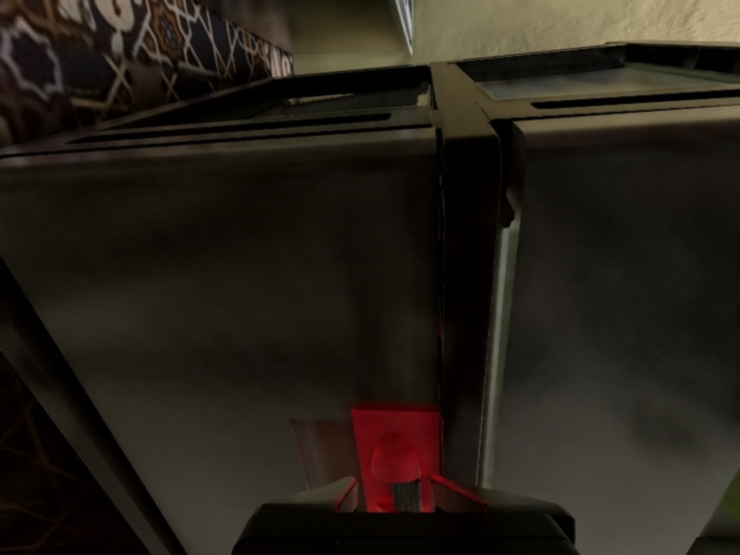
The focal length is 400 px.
Question: does point (117, 338) sit further than 0.063 m away from the lens
Answer: yes

Question: Looking at this photo, is point (71, 412) or point (449, 135) farther from where the picture was taken? Tell me briefly.
Answer: Point (71, 412) is farther.

Question: Find the distance between point (663, 251) and the camera. (Unit: metres) Tell me briefly.
Answer: Roughly 0.110 m.

Question: How far away from the viewer does point (436, 373) sit in metres? Tell me briefly.
Answer: 0.144 m.

Question: What's the z-distance of point (167, 537) from the camera in metres? Tell me briefly.
Answer: It's 0.231 m away.

